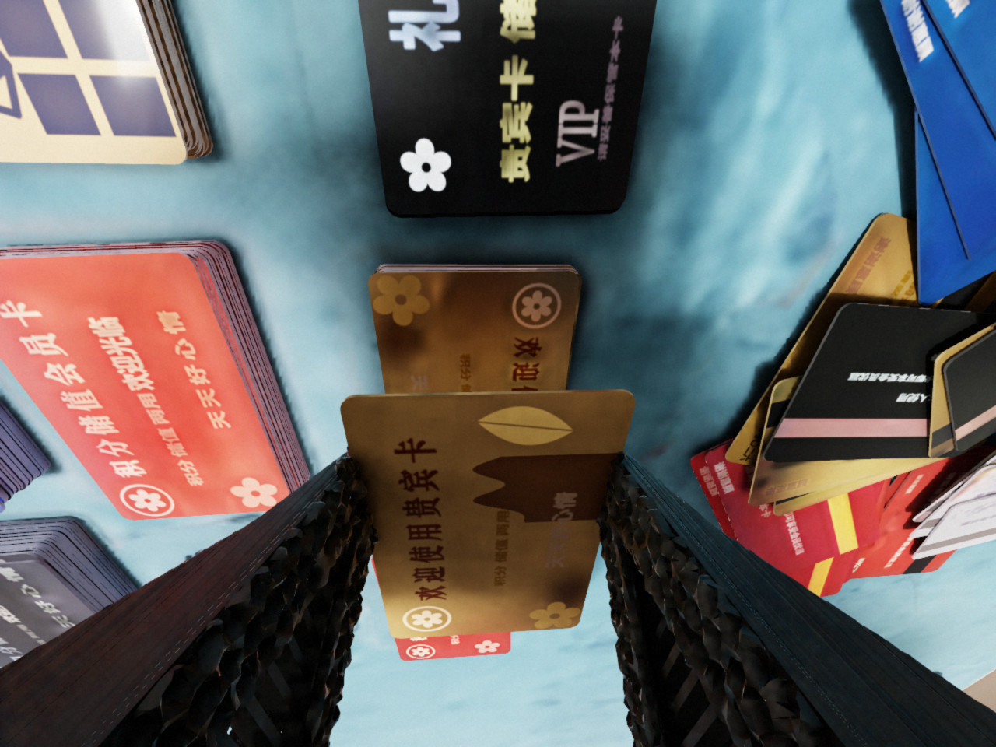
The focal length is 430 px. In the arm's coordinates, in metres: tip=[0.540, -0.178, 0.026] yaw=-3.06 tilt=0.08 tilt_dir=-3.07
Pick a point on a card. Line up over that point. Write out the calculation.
Card: pixel (945, 99)
Where the gripper would land: (483, 383)
Offset right in the image ~ 0.098 m
Offset up in the image ~ 0.073 m
Image right, in the arm's axes = (cos(yaw), sin(yaw)) = (cos(-3.06), sin(-3.06)) = (-0.997, -0.082)
Image up, in the arm's axes = (-sin(yaw), cos(yaw)) = (0.082, -0.997)
Move = offset right * image right + offset up * image up = 0.098 * (-0.997, -0.082) + 0.073 * (0.082, -0.997) = (-0.092, -0.081) m
New position = tip + move = (0.540, -0.178) + (-0.092, -0.081) = (0.448, -0.259) m
Length of the move = sqrt((-0.092)**2 + (-0.081)**2) = 0.123 m
Lined up before moving (within 0.02 m)? 0.123 >= 0.02, so no
